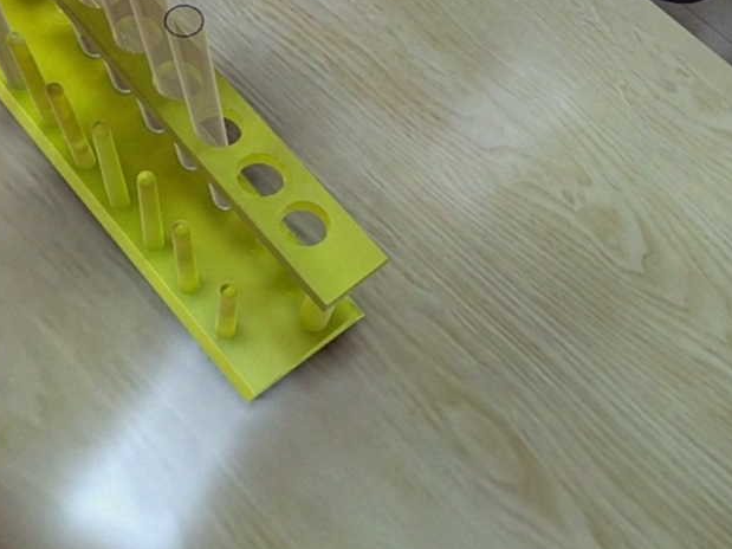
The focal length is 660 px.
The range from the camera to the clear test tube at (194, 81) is 26.6 cm.
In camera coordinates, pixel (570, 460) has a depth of 38.0 cm.
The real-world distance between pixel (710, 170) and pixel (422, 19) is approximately 23.5 cm.
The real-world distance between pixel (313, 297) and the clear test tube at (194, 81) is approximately 10.4 cm.
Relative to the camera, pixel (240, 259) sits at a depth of 37.2 cm.
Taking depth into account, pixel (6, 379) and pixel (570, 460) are 31.1 cm apart.
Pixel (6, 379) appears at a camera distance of 33.1 cm.
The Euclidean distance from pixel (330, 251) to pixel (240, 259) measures 9.0 cm.
